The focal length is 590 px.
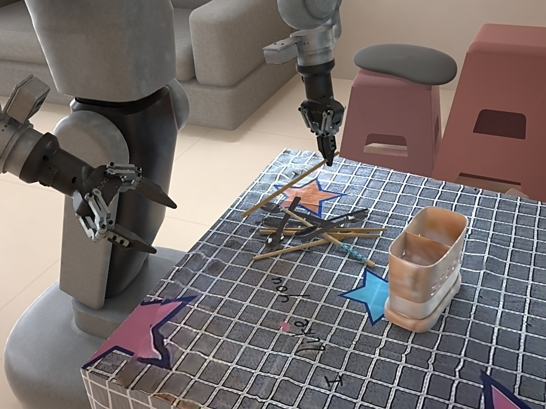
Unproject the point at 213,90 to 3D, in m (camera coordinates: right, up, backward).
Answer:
(-0.274, 0.520, -2.677)

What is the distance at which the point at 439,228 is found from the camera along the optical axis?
101.0 cm

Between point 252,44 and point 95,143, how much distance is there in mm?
1865

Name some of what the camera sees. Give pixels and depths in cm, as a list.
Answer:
- utensil holder (404, 305): 92.6 cm
- black spoon (358, 218): 121.3 cm
- plain wooden chopstick (254, 209): 101.0 cm

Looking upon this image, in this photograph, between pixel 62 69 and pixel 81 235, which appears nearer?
pixel 62 69

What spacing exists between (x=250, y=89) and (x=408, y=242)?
6.465ft

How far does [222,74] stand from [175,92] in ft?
4.862

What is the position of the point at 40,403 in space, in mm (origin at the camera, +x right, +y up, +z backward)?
(-510, -437, -1284)

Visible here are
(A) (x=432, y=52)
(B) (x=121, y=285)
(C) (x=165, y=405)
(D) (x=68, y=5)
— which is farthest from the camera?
(A) (x=432, y=52)

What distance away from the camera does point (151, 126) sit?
42.23 inches

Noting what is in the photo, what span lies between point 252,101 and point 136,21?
1.924m

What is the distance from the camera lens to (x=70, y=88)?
3.368 ft

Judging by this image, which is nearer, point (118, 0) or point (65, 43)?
point (118, 0)

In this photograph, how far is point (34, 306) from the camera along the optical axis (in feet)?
4.833

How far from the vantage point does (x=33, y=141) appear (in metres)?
0.709

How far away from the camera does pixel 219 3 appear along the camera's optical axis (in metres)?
2.587

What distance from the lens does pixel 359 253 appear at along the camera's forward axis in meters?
1.097

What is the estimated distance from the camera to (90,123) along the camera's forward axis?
3.283ft
